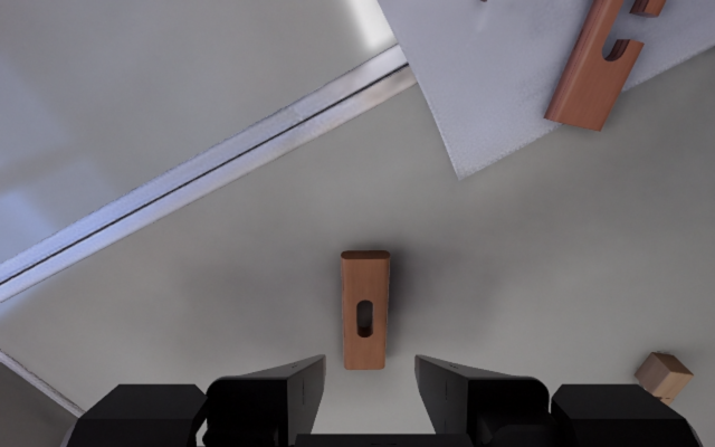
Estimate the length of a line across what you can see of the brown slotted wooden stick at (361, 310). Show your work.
Actual size ~ 2.8 cm
Opposite edges: (341, 310), (387, 310)
Size in the image = 387 - 341 = 46 px
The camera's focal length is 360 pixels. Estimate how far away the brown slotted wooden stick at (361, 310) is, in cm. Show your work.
Distance = focal length * actual size / size in the image = 360 * 2.8 / 46 = 21.9 cm
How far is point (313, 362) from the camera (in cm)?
16.6
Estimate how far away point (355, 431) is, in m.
0.29
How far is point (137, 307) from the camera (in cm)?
23.2
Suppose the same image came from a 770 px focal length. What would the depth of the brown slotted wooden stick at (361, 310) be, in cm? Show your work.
Distance = focal length * actual size / size in the image = 770 * 2.8 / 46 = 46.9 cm
